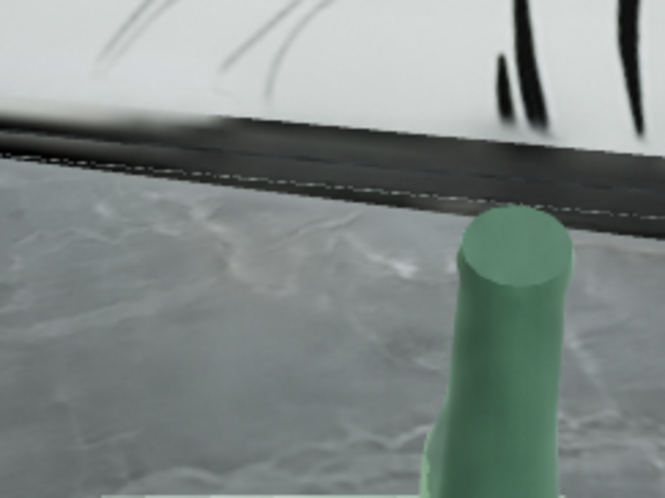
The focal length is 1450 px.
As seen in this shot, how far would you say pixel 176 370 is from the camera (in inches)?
9.97

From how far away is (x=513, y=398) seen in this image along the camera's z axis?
6.5cm

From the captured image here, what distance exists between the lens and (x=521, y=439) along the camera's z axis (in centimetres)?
6.7

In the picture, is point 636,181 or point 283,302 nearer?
point 283,302

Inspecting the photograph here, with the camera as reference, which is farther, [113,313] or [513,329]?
[113,313]

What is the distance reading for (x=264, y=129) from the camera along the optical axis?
323mm

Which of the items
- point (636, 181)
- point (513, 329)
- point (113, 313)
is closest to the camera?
point (513, 329)

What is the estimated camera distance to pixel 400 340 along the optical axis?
257 millimetres

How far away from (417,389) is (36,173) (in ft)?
0.298

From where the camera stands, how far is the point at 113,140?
323 mm

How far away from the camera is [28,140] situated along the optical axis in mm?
330

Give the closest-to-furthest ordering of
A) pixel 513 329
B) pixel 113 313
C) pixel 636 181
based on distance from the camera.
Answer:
pixel 513 329, pixel 113 313, pixel 636 181

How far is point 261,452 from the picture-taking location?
0.791ft

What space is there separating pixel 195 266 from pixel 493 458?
8.05 inches

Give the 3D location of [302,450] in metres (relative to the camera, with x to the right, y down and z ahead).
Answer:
(-0.005, 0.034, 0.241)

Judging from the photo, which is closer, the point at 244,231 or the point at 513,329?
the point at 513,329

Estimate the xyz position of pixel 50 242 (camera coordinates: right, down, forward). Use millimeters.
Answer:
(-53, -1, 275)

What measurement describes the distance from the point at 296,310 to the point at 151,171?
2.65 inches

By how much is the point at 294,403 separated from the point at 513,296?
19.0 cm

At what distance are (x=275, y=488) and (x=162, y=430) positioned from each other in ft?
0.074

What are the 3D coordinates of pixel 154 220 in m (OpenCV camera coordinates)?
(-0.034, -0.005, 0.278)

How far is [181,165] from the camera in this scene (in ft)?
1.071

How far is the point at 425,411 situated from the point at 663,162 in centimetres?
10.0
